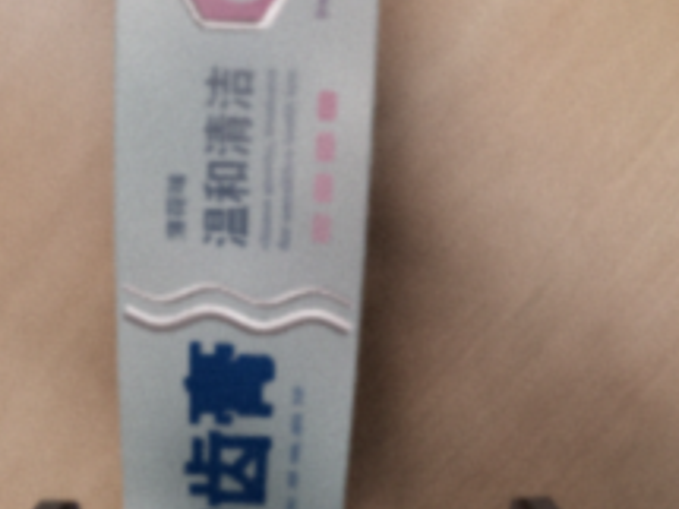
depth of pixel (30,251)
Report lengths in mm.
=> approximately 211 mm
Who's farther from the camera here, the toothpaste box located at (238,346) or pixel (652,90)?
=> pixel (652,90)
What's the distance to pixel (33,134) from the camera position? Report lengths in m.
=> approximately 0.204 m
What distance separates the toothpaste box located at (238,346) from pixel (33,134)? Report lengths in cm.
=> approximately 8.6 cm
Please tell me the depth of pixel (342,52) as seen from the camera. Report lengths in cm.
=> approximately 16.6 cm
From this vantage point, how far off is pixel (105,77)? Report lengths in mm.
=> approximately 202 mm
